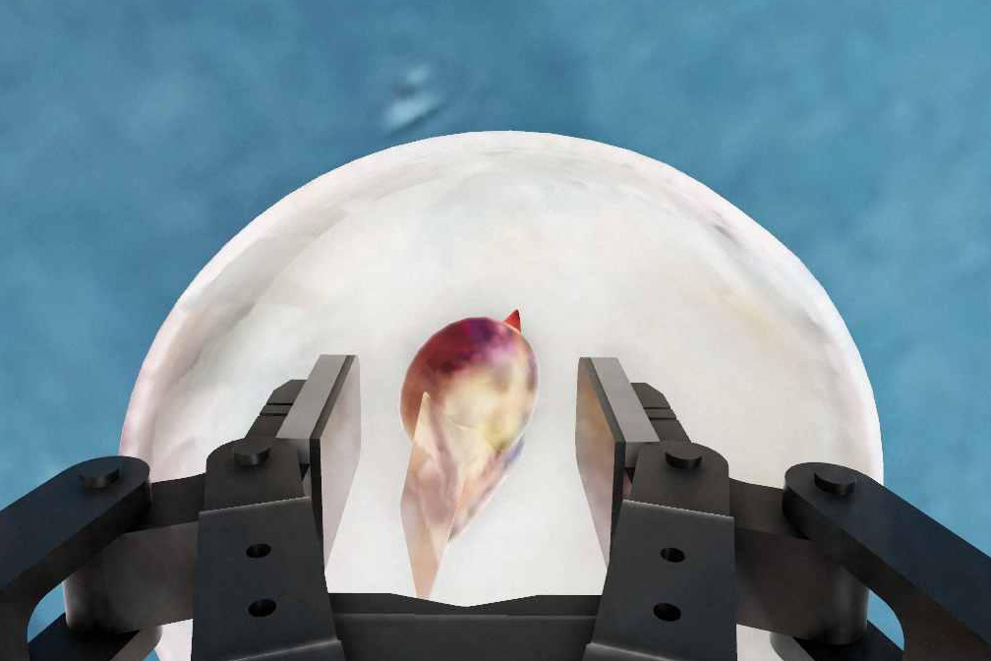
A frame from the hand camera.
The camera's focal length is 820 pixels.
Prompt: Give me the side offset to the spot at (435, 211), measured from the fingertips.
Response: 6 millimetres to the left

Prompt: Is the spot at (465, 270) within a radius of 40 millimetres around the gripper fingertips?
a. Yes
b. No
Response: a. Yes

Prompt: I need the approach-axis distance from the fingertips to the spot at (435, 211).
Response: 9 millimetres

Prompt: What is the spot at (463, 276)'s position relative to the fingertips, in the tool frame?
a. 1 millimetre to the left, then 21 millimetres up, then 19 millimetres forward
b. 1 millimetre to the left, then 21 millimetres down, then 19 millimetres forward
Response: a. 1 millimetre to the left, then 21 millimetres up, then 19 millimetres forward

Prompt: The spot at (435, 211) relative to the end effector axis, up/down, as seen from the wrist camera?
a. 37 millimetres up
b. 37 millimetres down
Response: a. 37 millimetres up

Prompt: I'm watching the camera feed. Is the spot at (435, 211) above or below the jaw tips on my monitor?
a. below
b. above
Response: b. above

